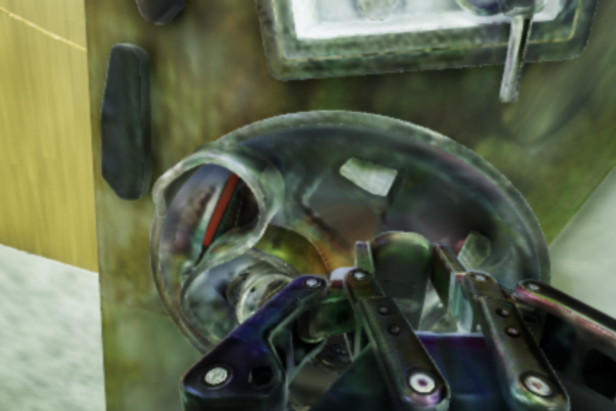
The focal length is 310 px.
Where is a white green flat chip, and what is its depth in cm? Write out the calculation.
Location: (361, 173)
Edges: (346, 162), (390, 185)
Size in pixels = sqrt((390 - 346)^2 + (185 - 162)^2) = 50 px
True size ≈ 3.3 cm
Distance = focal length * true size / size in pixels = 310 * 3.3 / 50 = 20.5 cm
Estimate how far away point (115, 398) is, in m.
0.367
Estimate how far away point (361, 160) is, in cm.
19.4
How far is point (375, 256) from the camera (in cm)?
15.9
